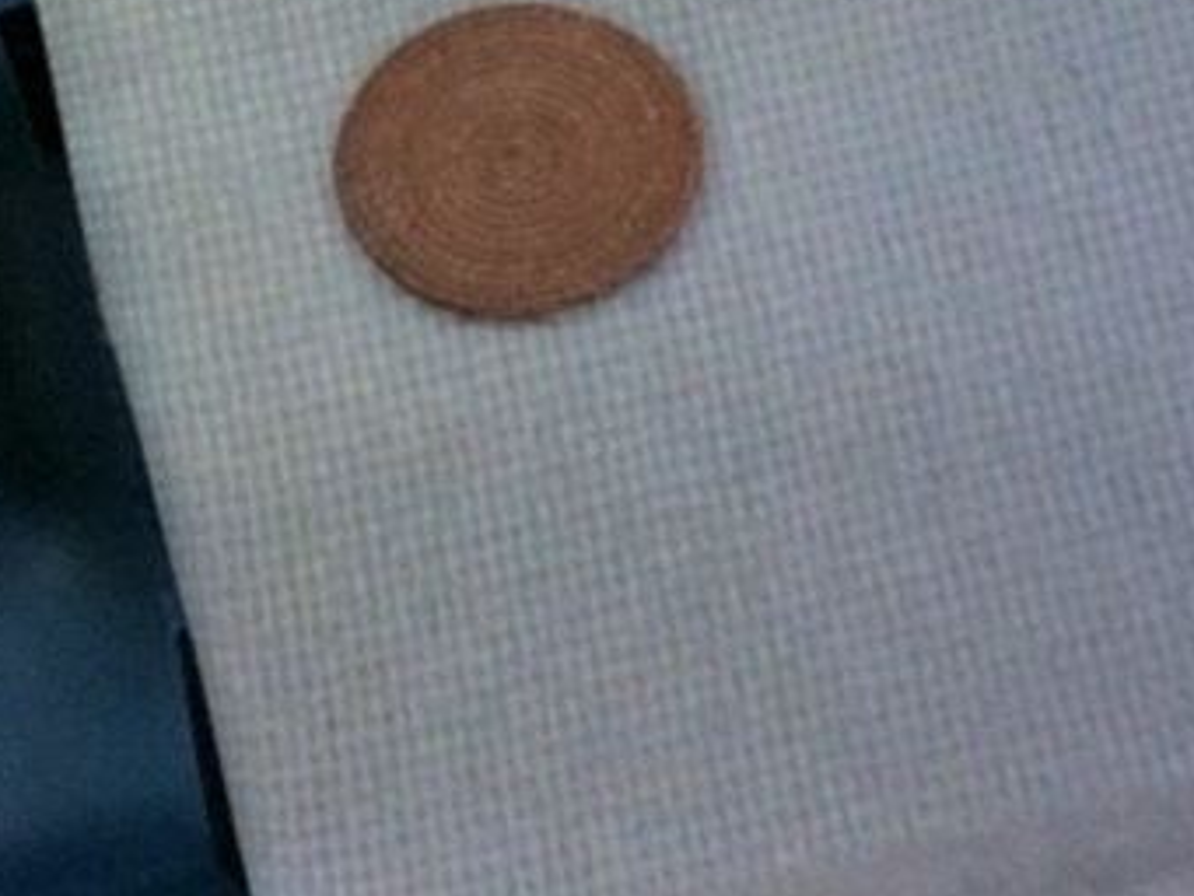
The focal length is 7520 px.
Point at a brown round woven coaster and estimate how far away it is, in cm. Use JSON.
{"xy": [551, 169], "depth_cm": 322.9}
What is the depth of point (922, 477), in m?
3.131
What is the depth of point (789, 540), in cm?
312.4
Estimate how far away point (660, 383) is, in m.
3.174
